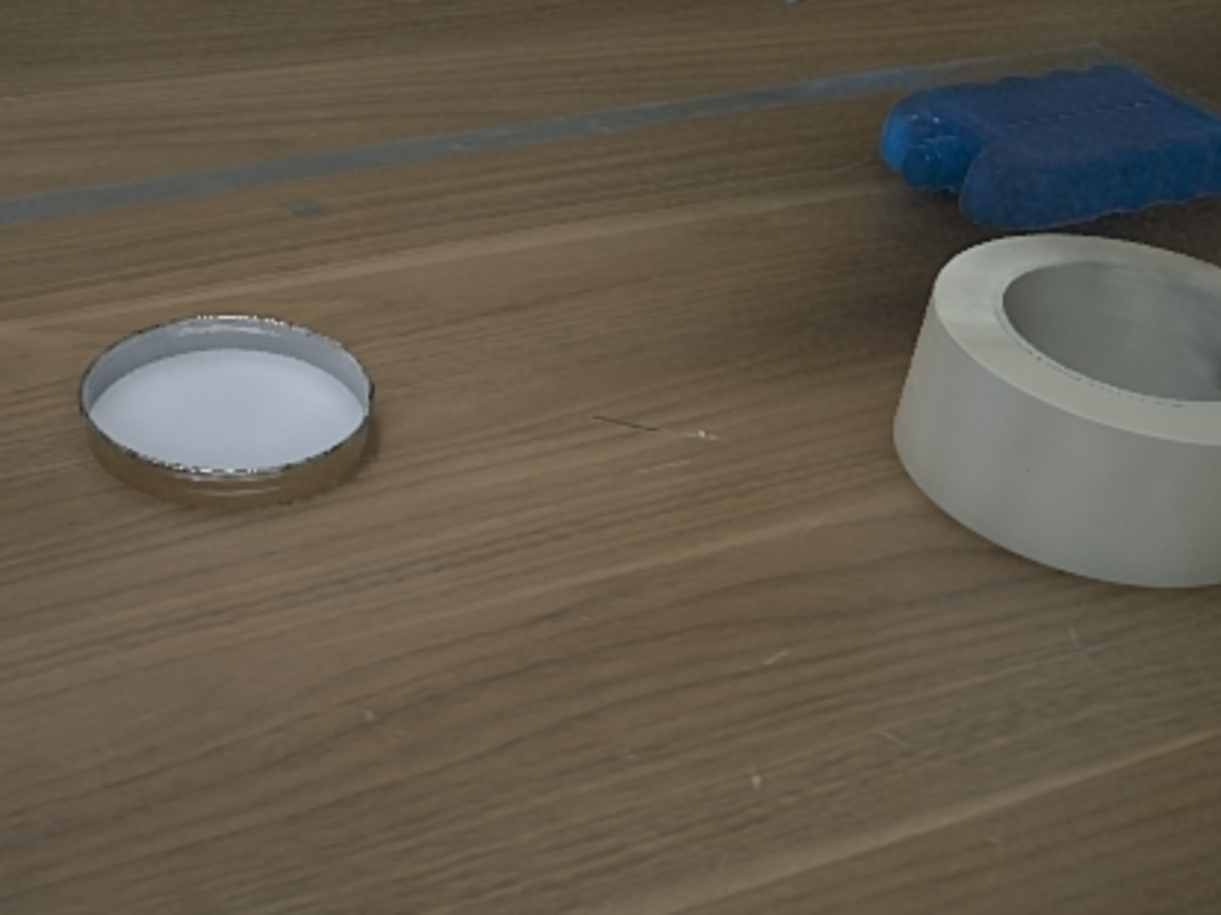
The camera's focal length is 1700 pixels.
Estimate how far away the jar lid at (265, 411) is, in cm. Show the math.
Real size ≈ 8.7 cm
Opposite edges: (80, 411), (370, 411)
Size in pixels = 370 - 80 = 290 px
Depth = focal length × real size / size in pixels = 1700 × 8.7 / 290 = 51.0 cm
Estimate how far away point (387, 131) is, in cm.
68.4
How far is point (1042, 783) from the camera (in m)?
0.409
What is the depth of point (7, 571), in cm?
44.9
